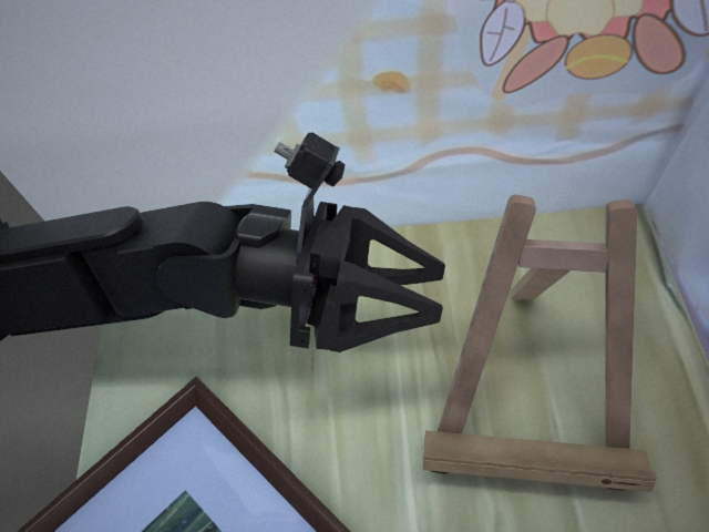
**Question:** From the camera, how far is the light wooden easel stand at x=628, y=468? A rough figure will do.
**Answer:** 21 inches

**Question:** Give me the depth of point x=606, y=400. A rough figure will do.
**Answer:** 21 inches

**Question:** camera distance: point x=29, y=247 less than point x=219, y=400? True or false?
**Answer:** true

**Question:** In this picture, how far from the camera is point x=448, y=401? A rough figure will do.
**Answer:** 22 inches

**Question:** Let me check the distance from the light wooden easel stand at x=628, y=468 to point x=29, y=247. A rough figure will do.
**Answer:** 19 inches

**Question:** Of point x=178, y=297 and point x=250, y=521, which has the smaller depth?
**Answer:** point x=178, y=297

